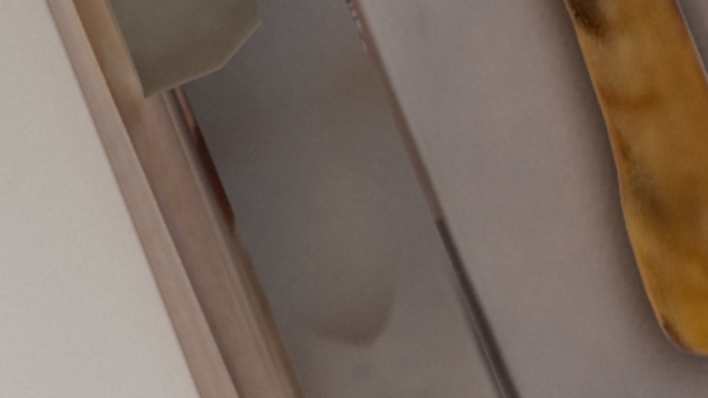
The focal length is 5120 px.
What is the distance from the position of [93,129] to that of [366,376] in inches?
8.52

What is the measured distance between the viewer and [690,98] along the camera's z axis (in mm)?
855

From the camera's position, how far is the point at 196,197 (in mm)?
788

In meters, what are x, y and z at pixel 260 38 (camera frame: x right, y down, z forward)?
(-0.016, -0.027, 0.870)

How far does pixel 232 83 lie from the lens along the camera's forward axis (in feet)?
2.854

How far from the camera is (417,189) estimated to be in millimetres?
872

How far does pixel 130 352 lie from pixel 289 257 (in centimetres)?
21.1

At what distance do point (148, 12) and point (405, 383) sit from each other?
0.495ft

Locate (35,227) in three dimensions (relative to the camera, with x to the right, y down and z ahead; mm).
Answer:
(-41, 4, 658)

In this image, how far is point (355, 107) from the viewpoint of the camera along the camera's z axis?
0.871 meters

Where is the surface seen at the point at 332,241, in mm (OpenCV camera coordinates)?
(-4, 7, 871)

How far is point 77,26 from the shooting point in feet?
2.282

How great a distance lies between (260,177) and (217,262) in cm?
9.1

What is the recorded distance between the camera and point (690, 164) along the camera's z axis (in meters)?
0.852

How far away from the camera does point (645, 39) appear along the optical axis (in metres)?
0.854

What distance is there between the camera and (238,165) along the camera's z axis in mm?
870
